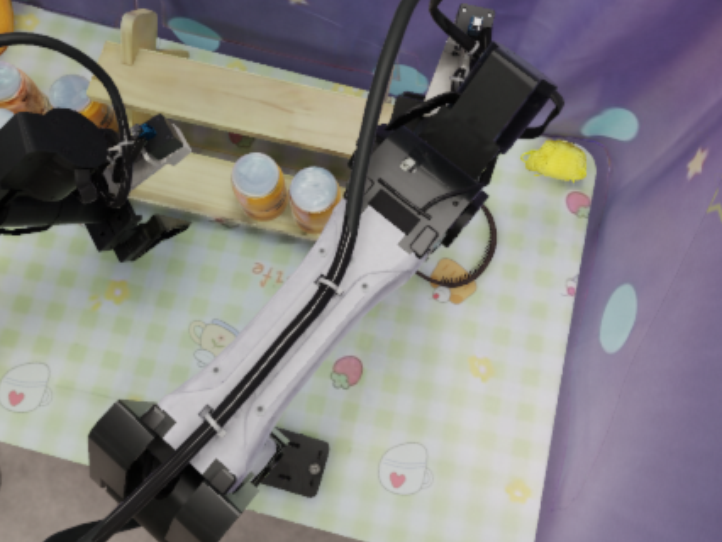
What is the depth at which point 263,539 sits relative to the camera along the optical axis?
1438 mm

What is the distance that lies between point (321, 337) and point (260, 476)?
0.365 meters

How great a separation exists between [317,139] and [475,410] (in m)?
0.405

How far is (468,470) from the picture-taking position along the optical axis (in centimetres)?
77.7

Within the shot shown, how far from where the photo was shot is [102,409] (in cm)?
77.3

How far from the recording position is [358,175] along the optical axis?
1.141 feet

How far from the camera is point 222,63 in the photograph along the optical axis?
2.891 feet

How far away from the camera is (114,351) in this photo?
78.8cm

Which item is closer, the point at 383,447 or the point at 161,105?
the point at 161,105

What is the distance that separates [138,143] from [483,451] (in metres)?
0.559

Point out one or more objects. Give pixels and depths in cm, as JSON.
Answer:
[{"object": "orange jar", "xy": [255, 212], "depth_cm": 74.9}]

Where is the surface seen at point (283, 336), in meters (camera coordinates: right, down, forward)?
(-0.043, 0.036, 0.333)

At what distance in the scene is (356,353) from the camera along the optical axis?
31.56 inches

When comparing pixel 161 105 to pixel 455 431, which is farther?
pixel 455 431

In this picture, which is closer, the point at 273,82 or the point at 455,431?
the point at 273,82

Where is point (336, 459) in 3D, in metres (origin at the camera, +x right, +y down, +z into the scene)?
(-0.031, 0.241, 0.773)

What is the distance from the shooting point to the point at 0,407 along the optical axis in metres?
0.768

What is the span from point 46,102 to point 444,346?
2.137ft
